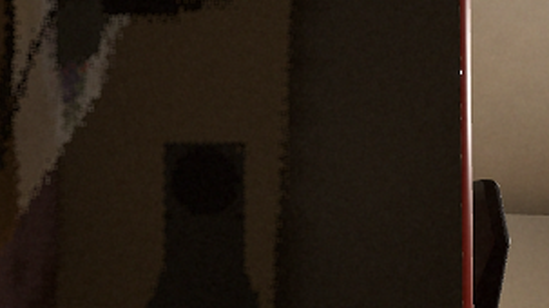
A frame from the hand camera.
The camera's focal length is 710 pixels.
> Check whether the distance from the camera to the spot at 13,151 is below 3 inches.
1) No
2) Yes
1)
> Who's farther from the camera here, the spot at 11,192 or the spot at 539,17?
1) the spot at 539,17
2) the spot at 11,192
1)
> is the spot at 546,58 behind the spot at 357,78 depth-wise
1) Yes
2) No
1)
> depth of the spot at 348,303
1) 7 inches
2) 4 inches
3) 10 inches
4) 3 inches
2)
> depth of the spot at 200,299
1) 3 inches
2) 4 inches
2)
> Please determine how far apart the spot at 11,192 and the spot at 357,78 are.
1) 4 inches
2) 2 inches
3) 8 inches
2)
